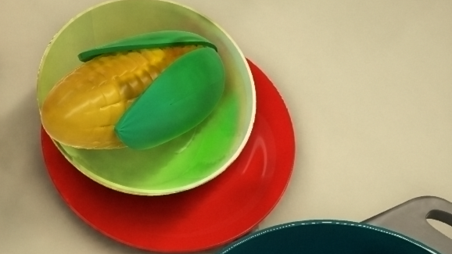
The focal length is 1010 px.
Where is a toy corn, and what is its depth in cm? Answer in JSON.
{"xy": [148, 112], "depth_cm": 34.1}
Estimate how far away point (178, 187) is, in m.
0.36
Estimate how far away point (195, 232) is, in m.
0.37
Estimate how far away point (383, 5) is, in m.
0.47
